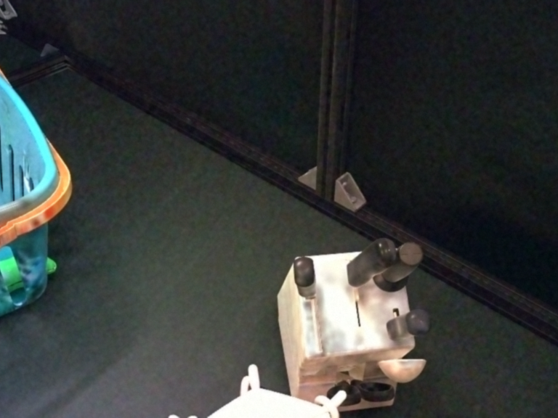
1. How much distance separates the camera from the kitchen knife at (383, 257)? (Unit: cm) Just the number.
36.4
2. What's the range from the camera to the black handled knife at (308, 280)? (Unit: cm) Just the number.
35.0
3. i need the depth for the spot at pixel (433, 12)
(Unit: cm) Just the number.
48.9
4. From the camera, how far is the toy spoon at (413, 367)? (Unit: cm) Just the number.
40.2
